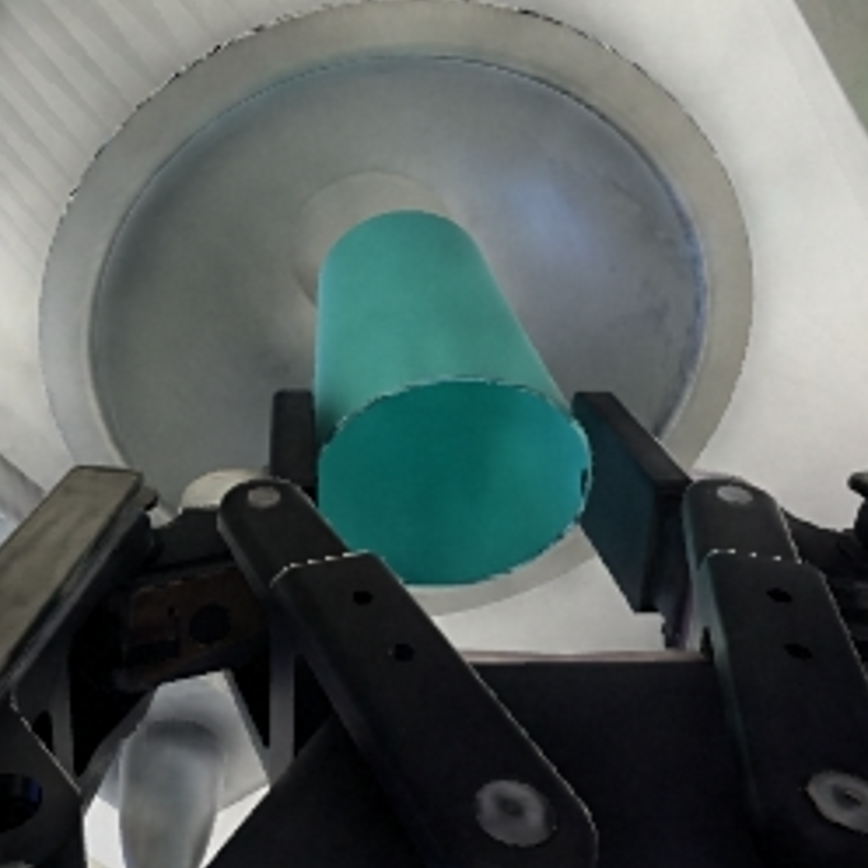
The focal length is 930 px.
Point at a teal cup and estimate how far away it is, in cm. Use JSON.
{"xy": [484, 414], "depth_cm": 19.7}
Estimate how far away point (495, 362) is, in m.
0.15
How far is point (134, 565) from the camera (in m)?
0.11
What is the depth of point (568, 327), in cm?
26.2
